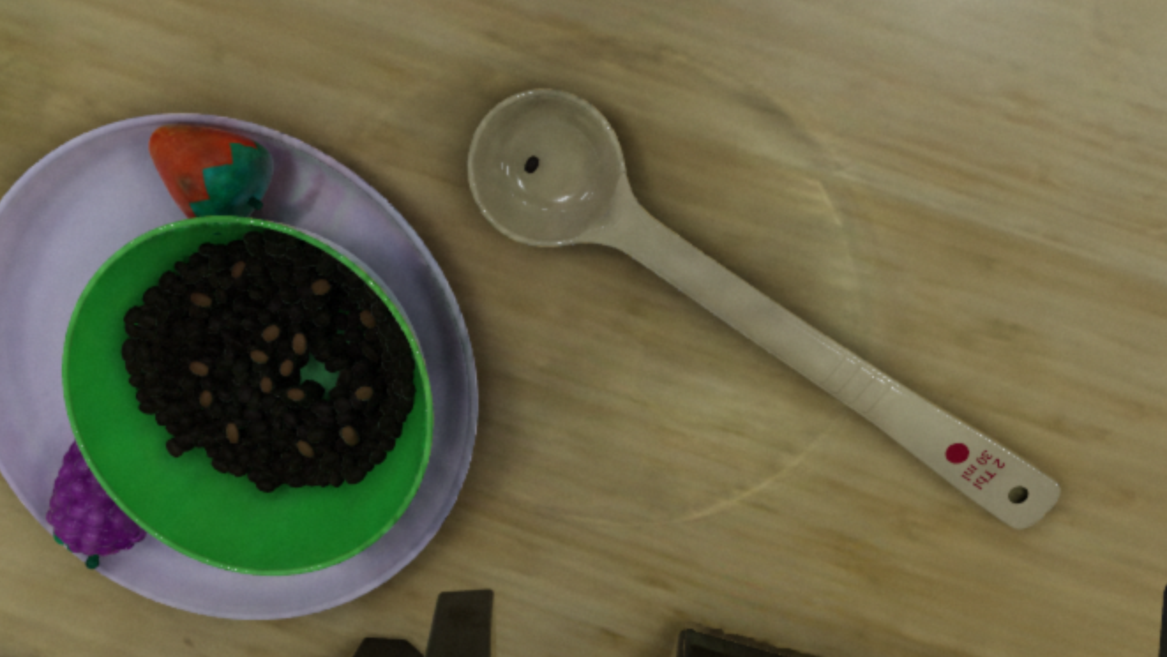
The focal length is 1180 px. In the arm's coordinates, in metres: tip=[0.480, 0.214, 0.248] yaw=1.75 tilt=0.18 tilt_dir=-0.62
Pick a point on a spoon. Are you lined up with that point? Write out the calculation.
Spoon: at (544, 122)
Going straight down, the gripper lands at: (747, 159)
Gap right in the image ≈ -0.084 m
Gap up in the image ≈ 0.015 m
Image right, in the arm's axes = (cos(yaw), sin(yaw)) = (cos(1.75), sin(1.75)) = (-0.178, 0.984)
Image up, in the arm's axes = (-sin(yaw), cos(yaw)) = (-0.984, -0.178)
Move = gap right * image right + gap up * image up = -0.084 * (-0.178, 0.984) + 0.015 * (-0.984, -0.178) = (0.000, -0.085) m
Target = tip + move = (0.480, 0.214) + (0.000, -0.085) = (0.480, 0.129) m
Length of the move = sqrt(0.000^2 + (-0.085)^2) = 0.085 m
Lined up (within 0.02 m)? 0.085 >= 0.02, so no
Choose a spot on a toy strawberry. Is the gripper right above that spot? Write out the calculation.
Toy strawberry: at (198, 173)
Going straight down, the gripper lands at: (747, 159)
Gap right in the image ≈ -0.220 m
Gap up in the image ≈ 0.001 m
Image right, in the arm's axes = (cos(yaw), sin(yaw)) = (cos(1.75), sin(1.75)) = (-0.178, 0.984)
Image up, in the arm's axes = (-sin(yaw), cos(yaw)) = (-0.984, -0.178)
Move = gap right * image right + gap up * image up = -0.220 * (-0.178, 0.984) + 0.001 * (-0.984, -0.178) = (0.038, -0.217) m
Target = tip + move = (0.480, 0.214) + (0.038, -0.217) = (0.518, -0.003) m
Length of the move = sqrt(0.038^2 + (-0.217)^2) = 0.220 m
Lined up (within 0.02 m)? 0.220 >= 0.02, so no
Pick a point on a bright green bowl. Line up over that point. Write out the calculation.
Bright green bowl: at (152, 437)
Going straight down, the gripper lands at: (747, 159)
Gap right in the image ≈ -0.261 m
Gap up in the image ≈ -0.121 m
Image right, in the arm's axes = (cos(yaw), sin(yaw)) = (cos(1.75), sin(1.75)) = (-0.178, 0.984)
Image up, in the arm's axes = (-sin(yaw), cos(yaw)) = (-0.984, -0.178)
Move = gap right * image right + gap up * image up = -0.261 * (-0.178, 0.984) + (-0.121) * (-0.984, -0.178) = (0.166, -0.235) m
Target = tip + move = (0.480, 0.214) + (0.166, -0.235) = (0.646, -0.021) m
Length of the move = sqrt(0.166^2 + (-0.235)^2) = 0.288 m
Lined up before moving (within 0.02 m)? 0.288 >= 0.02, so no
